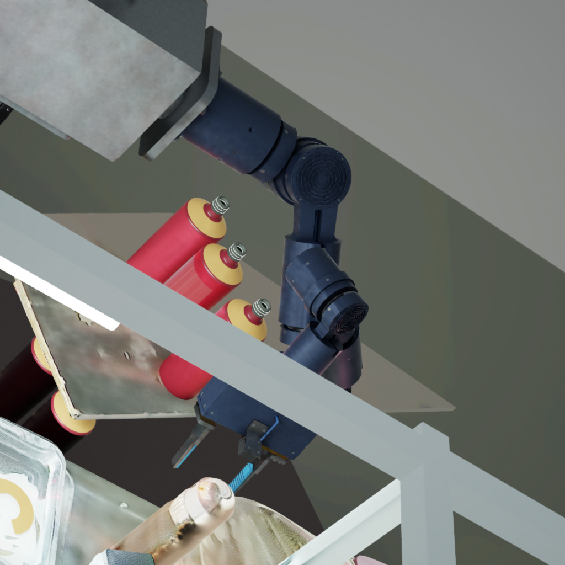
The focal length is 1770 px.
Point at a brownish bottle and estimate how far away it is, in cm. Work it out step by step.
Position in the image: (163, 536)
Endpoints: (161, 507), (194, 548)
Size in the image = √((194 - 161)² + (548 - 507)²) = 53 px
True size ≈ 7.2 cm
Depth = focal length × true size / size in the image = 1770 × 7.2 / 53 = 240.5 cm
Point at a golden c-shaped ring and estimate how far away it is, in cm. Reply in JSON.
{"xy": [10, 489], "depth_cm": 243.7}
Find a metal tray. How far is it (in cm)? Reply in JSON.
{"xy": [42, 470], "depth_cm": 250.3}
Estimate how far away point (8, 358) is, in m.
2.82
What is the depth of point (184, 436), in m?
2.99
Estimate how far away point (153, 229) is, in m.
2.87
